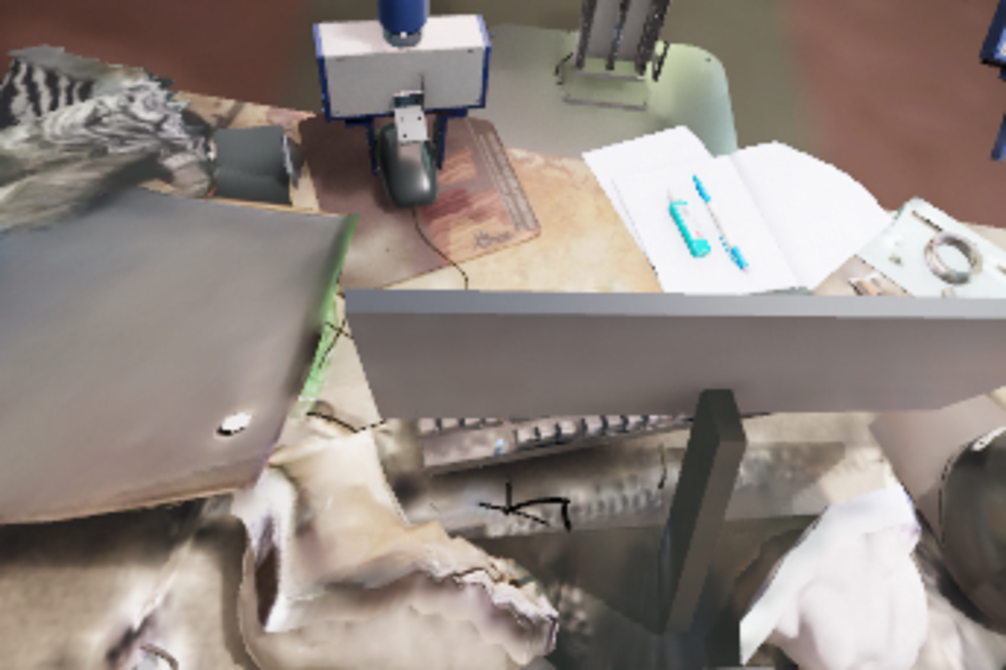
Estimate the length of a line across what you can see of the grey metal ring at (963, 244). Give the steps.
True span ~ 6.6 cm
Edges: (931, 237), (973, 279)
Span in pixels = sqrt((973 - 931)**2 + (279 - 237)**2) = 59 px
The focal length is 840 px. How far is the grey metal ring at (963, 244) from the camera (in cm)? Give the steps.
Distance from the camera = focal length * true span / span in pixels = 840 * 6.6 / 59 = 94.0 cm
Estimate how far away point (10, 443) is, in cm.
62.6
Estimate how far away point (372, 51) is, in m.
0.744
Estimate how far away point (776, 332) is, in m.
0.472
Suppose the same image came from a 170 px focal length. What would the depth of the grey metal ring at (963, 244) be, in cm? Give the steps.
Distance from the camera = focal length * true span / span in pixels = 170 * 6.6 / 59 = 19.0 cm
